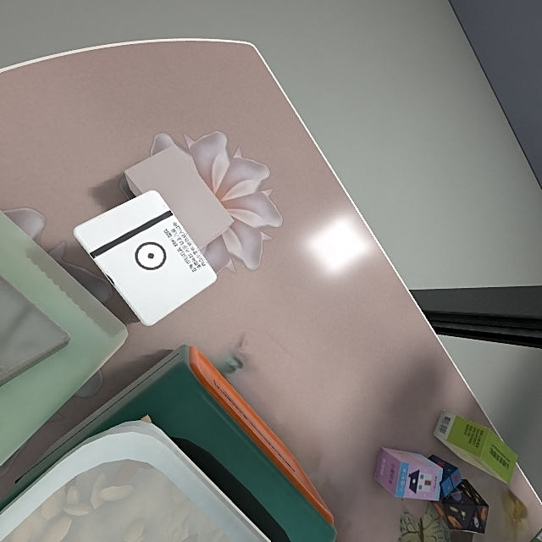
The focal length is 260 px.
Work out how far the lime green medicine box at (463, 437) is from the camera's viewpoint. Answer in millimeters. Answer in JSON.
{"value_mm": 387}
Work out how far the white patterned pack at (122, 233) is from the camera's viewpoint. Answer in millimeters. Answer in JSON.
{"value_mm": 173}
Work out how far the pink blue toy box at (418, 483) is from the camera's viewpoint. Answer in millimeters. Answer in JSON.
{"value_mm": 353}
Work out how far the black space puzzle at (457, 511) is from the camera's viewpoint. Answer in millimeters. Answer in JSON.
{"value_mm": 364}
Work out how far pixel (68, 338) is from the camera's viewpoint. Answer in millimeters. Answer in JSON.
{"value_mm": 133}
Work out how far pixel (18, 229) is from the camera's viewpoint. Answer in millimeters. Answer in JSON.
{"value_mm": 220}
